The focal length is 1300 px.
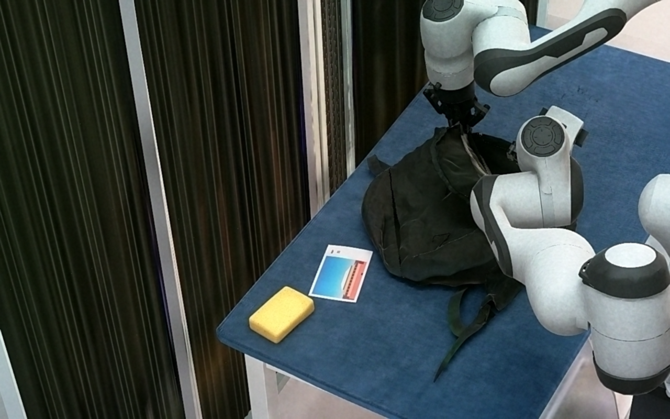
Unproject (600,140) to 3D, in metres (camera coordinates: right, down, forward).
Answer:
(0.554, -0.145, 2.719)

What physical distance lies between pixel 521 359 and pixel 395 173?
47.7 cm

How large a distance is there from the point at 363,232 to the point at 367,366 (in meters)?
0.345

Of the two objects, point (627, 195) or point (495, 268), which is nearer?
point (495, 268)

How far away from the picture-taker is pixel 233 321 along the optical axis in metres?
2.370

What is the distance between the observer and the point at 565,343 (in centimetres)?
230.3

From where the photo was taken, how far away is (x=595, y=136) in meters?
2.728

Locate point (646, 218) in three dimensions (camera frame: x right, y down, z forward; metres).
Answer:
(0.482, 0.014, 2.012)

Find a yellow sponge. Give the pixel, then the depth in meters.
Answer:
(292, 314), 2.339 meters

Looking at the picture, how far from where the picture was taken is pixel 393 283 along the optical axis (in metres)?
2.429

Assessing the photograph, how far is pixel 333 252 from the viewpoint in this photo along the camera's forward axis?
2.493 meters

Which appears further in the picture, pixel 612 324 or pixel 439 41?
pixel 439 41

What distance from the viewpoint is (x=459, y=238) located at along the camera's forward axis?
2.380 metres

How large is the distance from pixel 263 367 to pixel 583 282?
2.580 ft

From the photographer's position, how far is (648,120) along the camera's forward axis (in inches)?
108.71

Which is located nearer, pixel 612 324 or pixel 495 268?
pixel 612 324

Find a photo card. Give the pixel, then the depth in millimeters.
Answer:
[334, 280], 2435 millimeters

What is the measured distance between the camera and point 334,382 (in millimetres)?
2255

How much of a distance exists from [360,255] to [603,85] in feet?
2.462
